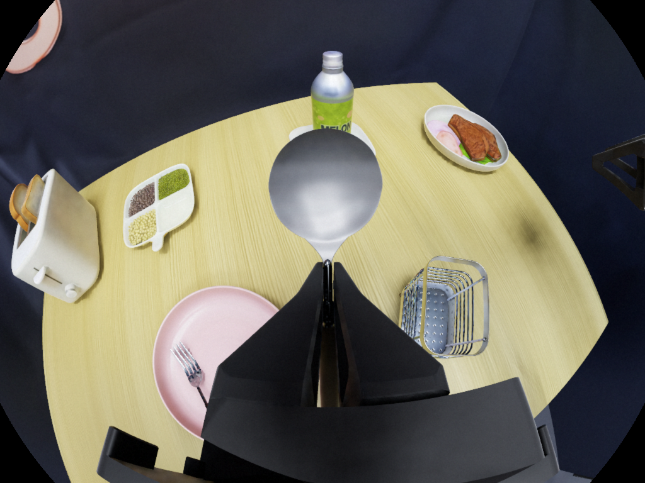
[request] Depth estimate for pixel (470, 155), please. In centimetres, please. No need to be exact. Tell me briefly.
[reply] About 42 cm from the camera.
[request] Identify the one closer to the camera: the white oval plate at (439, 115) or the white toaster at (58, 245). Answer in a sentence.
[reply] The nearer one is the white toaster.
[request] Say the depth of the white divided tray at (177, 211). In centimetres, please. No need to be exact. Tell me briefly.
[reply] Approximately 38 cm.
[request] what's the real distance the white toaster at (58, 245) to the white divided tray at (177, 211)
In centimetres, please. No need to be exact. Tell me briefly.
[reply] Best guess: 23 cm.
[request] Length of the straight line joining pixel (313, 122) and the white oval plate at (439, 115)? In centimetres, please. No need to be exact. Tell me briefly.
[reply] Around 33 cm, point to point.
